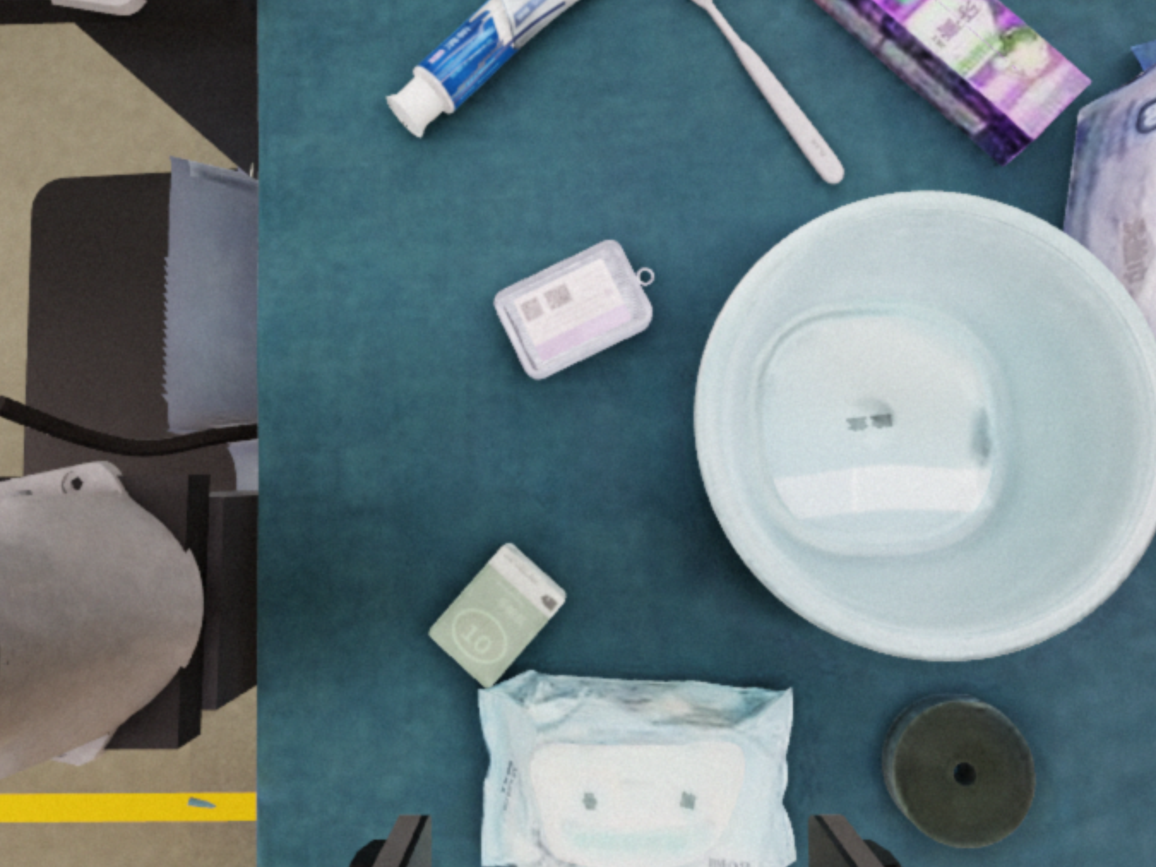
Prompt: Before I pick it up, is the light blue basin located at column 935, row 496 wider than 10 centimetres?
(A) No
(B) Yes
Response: B

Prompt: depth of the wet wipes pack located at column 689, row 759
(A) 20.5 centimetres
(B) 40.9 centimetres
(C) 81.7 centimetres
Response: B

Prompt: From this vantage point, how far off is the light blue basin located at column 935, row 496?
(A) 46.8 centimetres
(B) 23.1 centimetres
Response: A

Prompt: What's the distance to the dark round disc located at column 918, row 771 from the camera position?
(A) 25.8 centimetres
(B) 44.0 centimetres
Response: B

